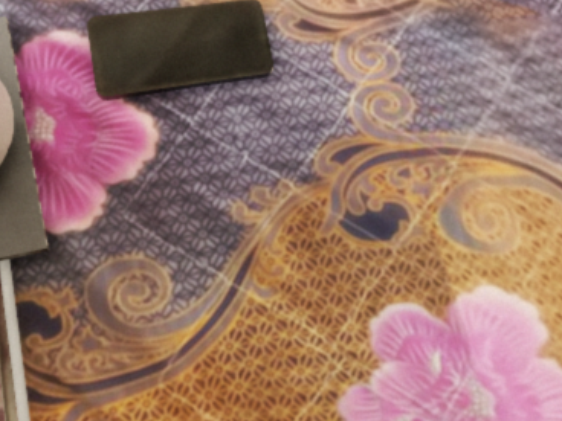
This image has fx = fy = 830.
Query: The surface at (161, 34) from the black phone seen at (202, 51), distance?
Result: 4.3 centimeters
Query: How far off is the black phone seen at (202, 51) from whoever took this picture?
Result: 79.2 centimeters
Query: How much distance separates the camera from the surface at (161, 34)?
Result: 79.2 centimeters
